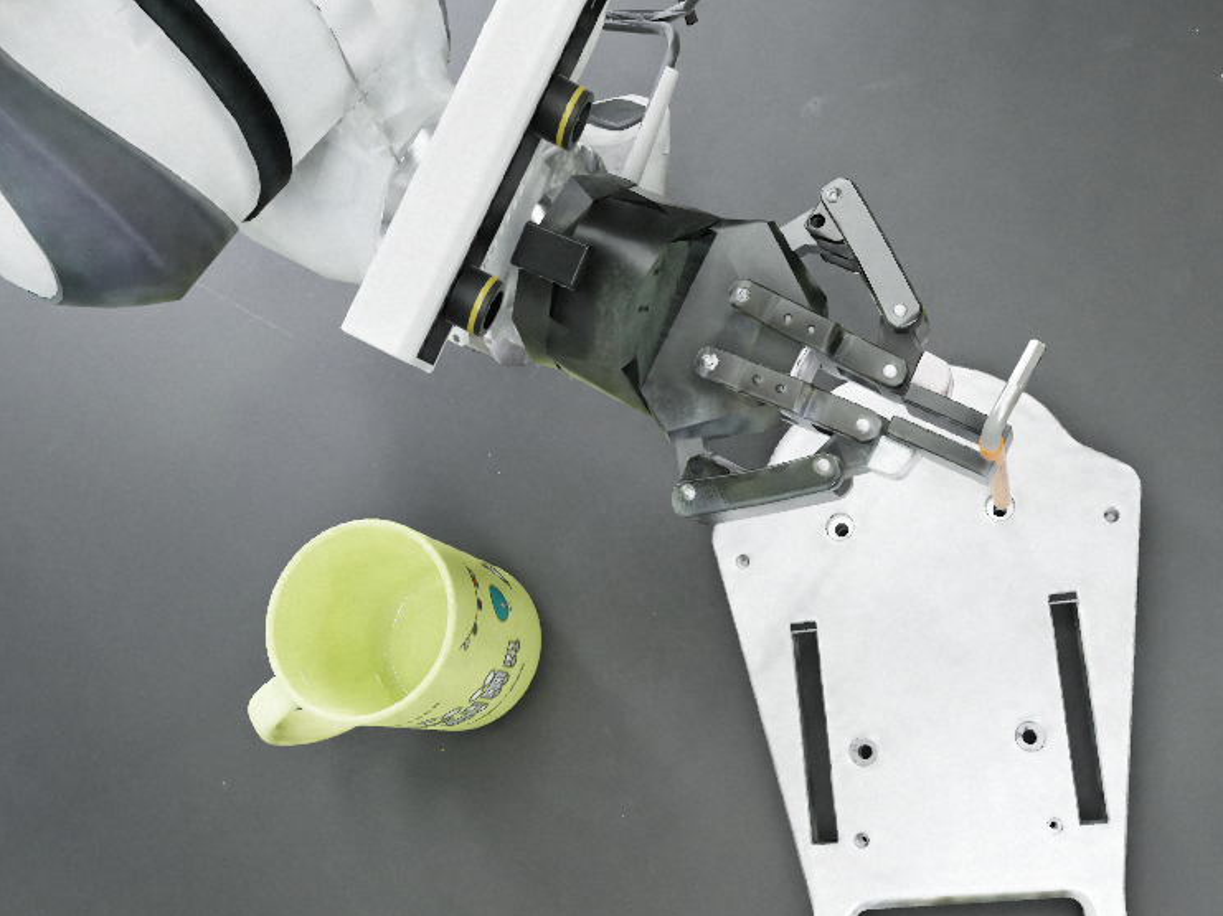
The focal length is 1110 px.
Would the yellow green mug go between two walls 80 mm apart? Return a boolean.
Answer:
false
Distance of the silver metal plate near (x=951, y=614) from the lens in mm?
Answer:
about 482 mm
